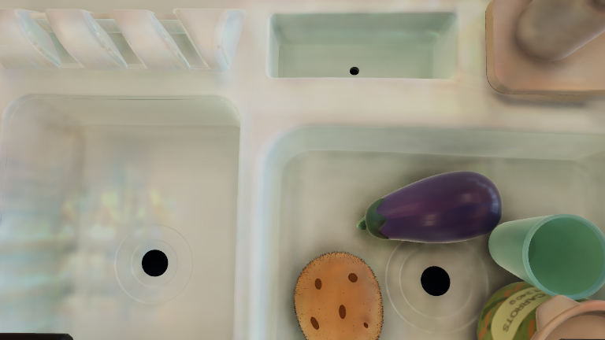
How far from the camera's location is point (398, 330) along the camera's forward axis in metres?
0.237

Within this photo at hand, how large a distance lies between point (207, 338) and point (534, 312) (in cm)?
18.0

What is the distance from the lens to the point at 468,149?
22.7 cm

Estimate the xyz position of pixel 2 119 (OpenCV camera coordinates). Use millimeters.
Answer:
(-153, -26, 197)

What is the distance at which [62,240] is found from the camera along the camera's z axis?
0.239 metres

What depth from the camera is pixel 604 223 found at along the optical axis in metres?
0.230

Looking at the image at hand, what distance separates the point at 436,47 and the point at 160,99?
0.156 m

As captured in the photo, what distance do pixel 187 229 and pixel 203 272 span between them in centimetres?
2.8

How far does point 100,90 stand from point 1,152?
0.194 ft

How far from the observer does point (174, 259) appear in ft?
0.794

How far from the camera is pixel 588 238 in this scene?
19.4cm

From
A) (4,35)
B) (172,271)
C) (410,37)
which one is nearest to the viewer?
(4,35)

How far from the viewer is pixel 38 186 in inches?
8.68

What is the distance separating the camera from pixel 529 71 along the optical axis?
7.19 inches

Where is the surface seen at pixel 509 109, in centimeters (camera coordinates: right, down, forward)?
(10.0, -3.0, 18.8)

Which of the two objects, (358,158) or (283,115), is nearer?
(283,115)

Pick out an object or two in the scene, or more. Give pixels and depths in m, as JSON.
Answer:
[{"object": "orange-brown spotted oval food", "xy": [330, 288], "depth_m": 0.208}, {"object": "mint green cup", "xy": [532, 253], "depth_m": 0.236}, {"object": "purple eggplant", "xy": [433, 217], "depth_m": 0.205}]

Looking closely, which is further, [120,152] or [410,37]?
[120,152]
